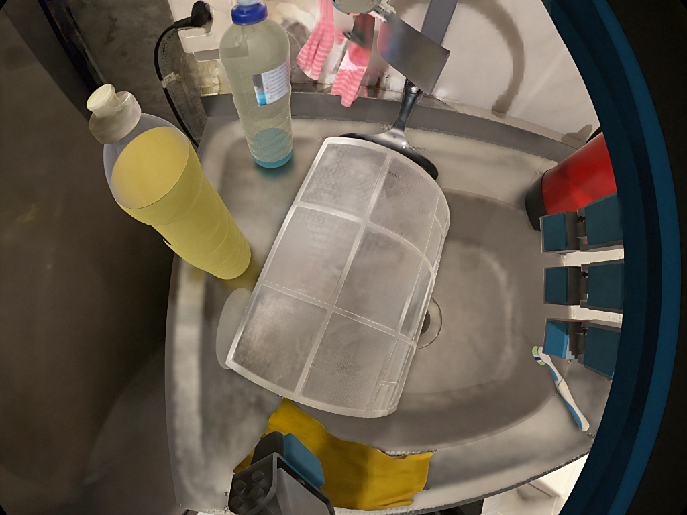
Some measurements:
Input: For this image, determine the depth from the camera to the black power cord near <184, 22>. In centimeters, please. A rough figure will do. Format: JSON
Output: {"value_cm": 20}
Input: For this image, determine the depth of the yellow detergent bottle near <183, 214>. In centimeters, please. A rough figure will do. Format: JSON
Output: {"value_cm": 16}
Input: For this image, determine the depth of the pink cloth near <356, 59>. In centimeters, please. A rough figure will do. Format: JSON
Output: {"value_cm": 22}
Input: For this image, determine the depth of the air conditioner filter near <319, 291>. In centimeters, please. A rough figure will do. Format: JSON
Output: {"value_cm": 29}
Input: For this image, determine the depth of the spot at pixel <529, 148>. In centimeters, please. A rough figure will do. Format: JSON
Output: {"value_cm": 40}
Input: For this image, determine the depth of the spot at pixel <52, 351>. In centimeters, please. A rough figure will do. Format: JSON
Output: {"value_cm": 17}
